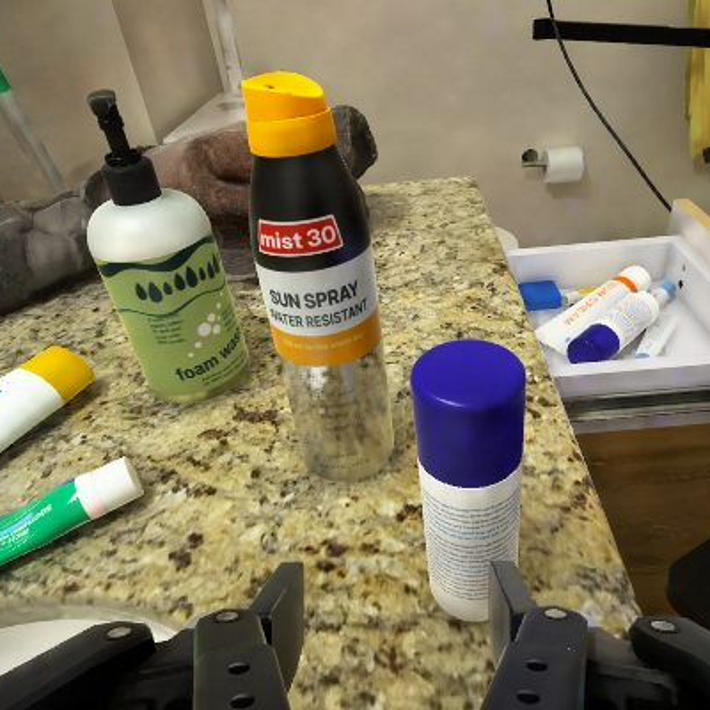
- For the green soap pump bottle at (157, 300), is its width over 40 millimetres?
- Yes
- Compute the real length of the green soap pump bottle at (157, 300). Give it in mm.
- 126 millimetres
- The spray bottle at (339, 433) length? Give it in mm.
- 192 millimetres
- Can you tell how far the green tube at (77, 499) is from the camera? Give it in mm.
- 289 millimetres
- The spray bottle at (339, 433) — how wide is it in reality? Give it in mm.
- 50 millimetres
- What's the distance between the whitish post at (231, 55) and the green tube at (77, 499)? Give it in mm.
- 1309 millimetres
